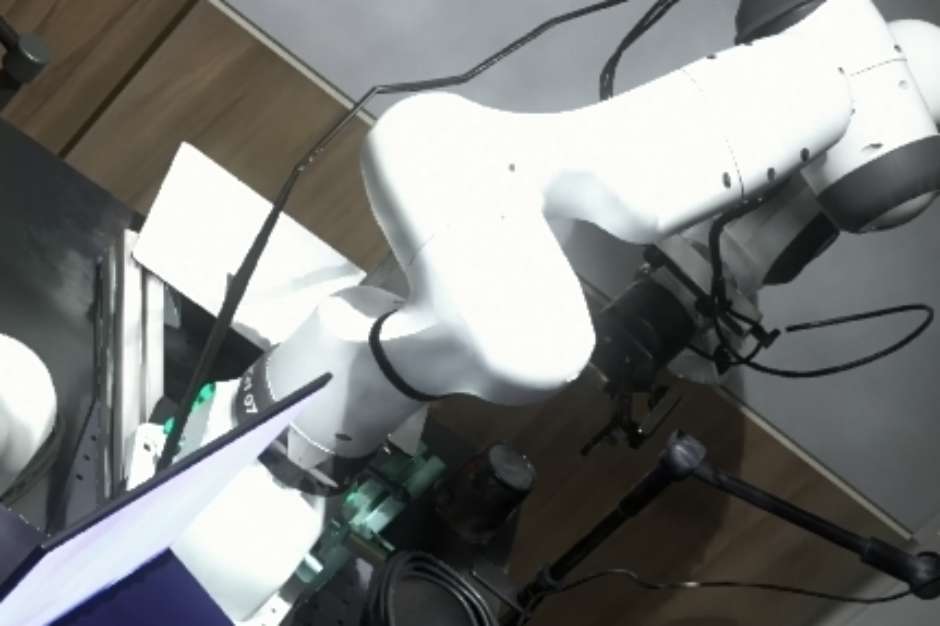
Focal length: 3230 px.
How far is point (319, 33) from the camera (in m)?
3.107
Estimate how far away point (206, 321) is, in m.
2.813
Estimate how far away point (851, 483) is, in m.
3.282
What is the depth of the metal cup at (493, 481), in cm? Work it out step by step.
True span ≈ 9.4 cm
Edge pixels: (448, 527), (523, 452)
Apparent span = √((523 − 448)² + (527 − 452)²) = 106 px
Distance = focal length × true span ÷ apparent span = 3230 × 9.4 ÷ 106 = 286.4 cm
